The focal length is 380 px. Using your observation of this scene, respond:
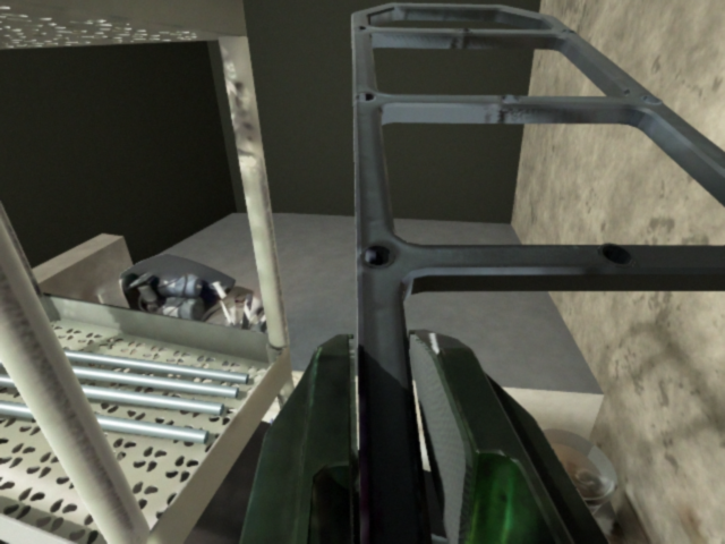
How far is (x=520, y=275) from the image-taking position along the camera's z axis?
124 millimetres

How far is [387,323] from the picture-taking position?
0.107m

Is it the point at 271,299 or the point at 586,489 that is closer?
the point at 271,299

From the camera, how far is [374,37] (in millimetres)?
288

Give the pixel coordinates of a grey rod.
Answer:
(172,383)

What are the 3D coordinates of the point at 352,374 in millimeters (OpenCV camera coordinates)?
(-2, 20, 72)

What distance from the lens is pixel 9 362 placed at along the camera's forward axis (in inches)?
5.04

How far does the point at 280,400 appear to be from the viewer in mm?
347

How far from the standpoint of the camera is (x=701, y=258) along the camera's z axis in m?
0.127

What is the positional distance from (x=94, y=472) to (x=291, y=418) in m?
0.144

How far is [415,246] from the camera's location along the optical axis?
128 millimetres

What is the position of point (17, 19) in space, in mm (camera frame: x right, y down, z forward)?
(-134, -98, 148)

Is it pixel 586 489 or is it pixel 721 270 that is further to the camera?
pixel 586 489

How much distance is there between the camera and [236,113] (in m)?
0.233

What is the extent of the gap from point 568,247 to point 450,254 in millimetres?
41

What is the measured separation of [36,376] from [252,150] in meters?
0.165

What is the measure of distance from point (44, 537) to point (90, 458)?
0.086 metres

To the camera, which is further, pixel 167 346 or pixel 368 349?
pixel 167 346
